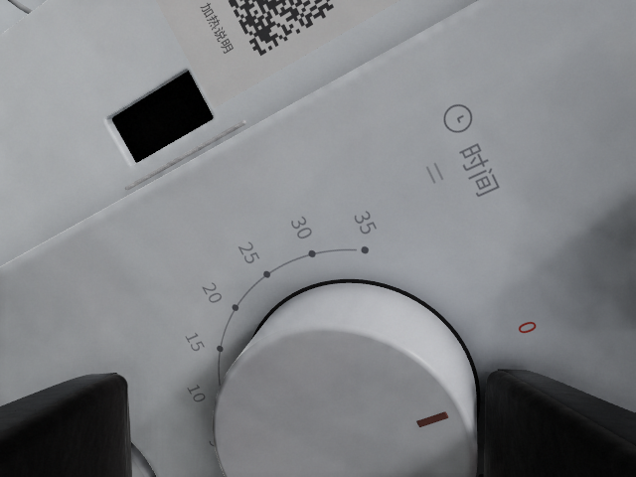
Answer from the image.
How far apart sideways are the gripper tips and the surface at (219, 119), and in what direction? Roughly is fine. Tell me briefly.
Something like 2 centimeters left.
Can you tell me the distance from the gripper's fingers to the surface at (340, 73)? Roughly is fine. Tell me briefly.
7 centimeters in a straight line.
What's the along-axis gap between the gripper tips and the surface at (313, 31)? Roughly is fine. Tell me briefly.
Roughly 4 centimeters ahead of the tips.
